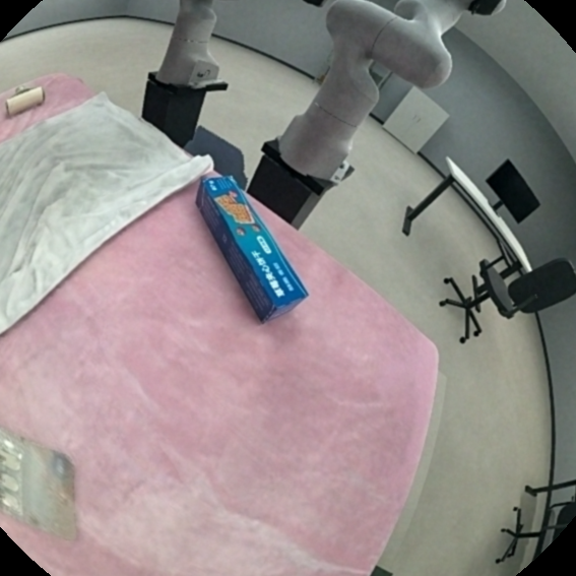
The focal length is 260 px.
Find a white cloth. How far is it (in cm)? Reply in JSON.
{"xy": [86, 158], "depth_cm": 31.1}
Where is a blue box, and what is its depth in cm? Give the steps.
Location: (212, 197)
Edges: (224, 257), (268, 231)
Size in the image = √((268 − 224)² + (257 − 231)²) = 51 px
True size ≈ 6.8 cm
Depth = focal length × true size ÷ size in the image = 260 × 6.8 ÷ 51 = 34.7 cm
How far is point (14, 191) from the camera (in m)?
0.22
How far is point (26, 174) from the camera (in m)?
0.23
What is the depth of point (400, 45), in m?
0.25
